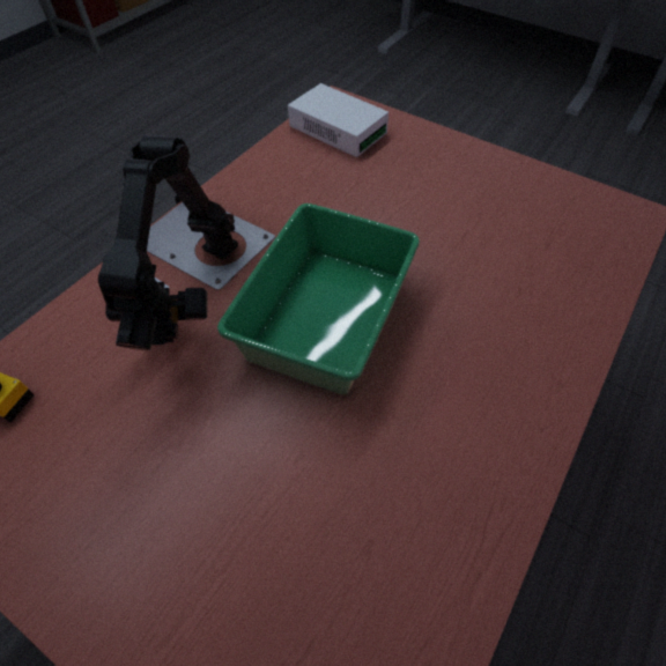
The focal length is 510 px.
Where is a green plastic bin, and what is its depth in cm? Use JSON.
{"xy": [294, 315], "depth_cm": 115.8}
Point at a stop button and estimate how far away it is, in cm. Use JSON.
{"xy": [8, 399], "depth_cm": 97.1}
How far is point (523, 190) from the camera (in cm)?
143.7
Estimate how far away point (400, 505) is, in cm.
91.4
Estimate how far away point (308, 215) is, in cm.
120.4
